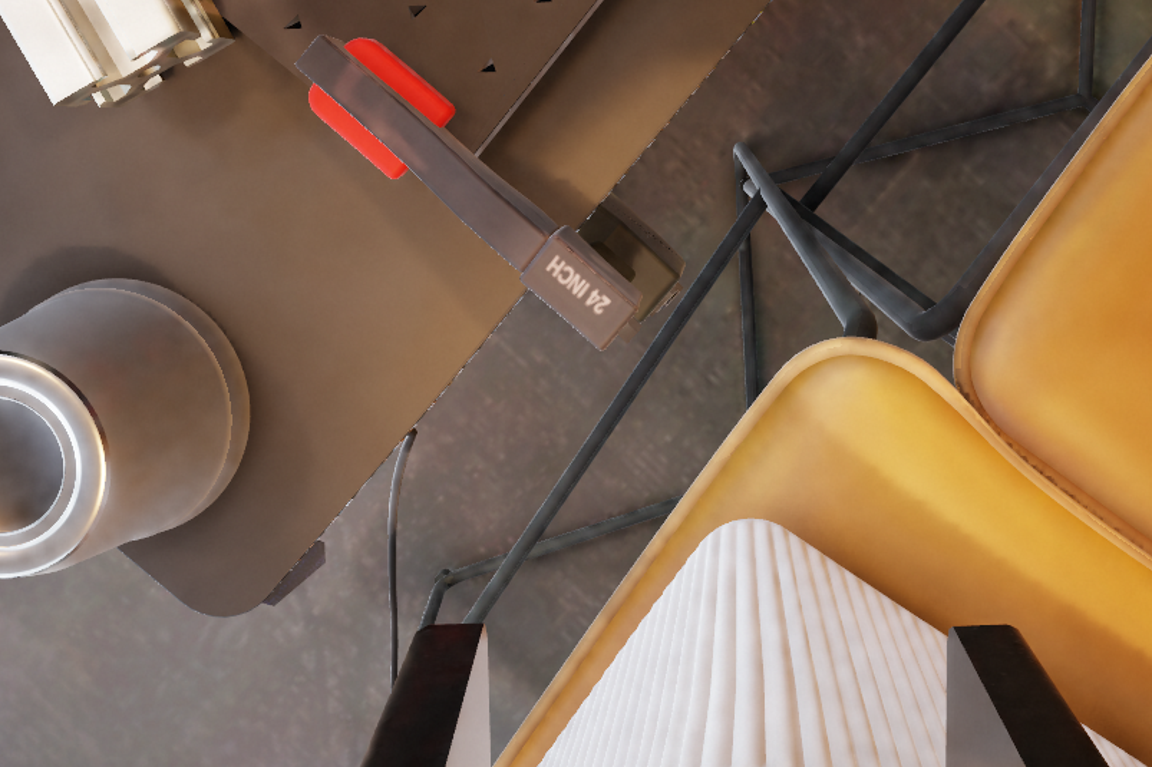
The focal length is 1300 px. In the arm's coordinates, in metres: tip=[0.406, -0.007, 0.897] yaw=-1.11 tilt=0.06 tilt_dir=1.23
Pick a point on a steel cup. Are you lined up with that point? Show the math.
Steel cup: at (15, 462)
Spot straight below the gripper: (719, 205)
Gap right in the image ≈ -0.173 m
Gap up in the image ≈ -0.022 m
Image right, in the arm's axes = (cos(yaw), sin(yaw)) = (cos(-1.11), sin(-1.11)) = (0.445, -0.896)
Image up, in the arm's axes = (-sin(yaw), cos(yaw)) = (0.896, 0.445)
Move = gap right × image right + gap up × image up = -0.173 × (0.445, -0.896) + (-0.022) × (0.896, 0.445) = (-0.097, 0.145) m
Target = tip + move = (0.406, -0.007) + (-0.097, 0.145) = (0.309, 0.138) m
Distance to move = √((-0.097)² + 0.145²) = 0.174 m
Lined up (within 0.02 m)? 0.174 ≥ 0.02, so no
